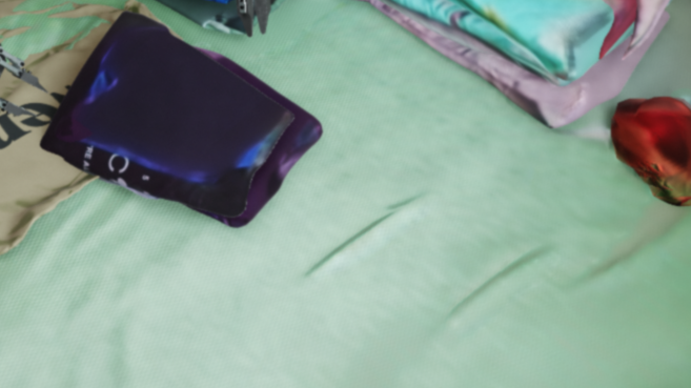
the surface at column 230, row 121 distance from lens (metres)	1.5
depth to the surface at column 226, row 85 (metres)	1.6
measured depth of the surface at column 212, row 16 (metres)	1.8
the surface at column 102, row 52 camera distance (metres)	1.6
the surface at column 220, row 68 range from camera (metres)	1.6
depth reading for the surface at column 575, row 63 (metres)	1.6
